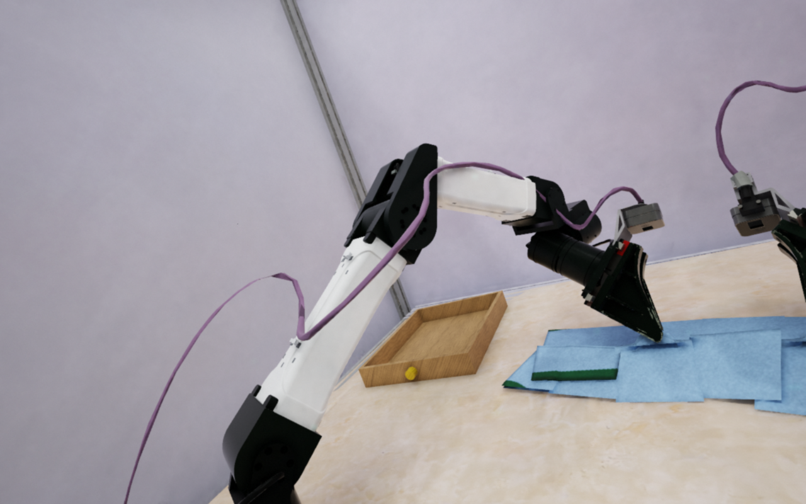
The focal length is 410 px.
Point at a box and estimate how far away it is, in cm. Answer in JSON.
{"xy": [464, 348], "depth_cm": 77.0}
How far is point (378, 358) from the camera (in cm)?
81.6
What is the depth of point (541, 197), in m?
0.57
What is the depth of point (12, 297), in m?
0.50
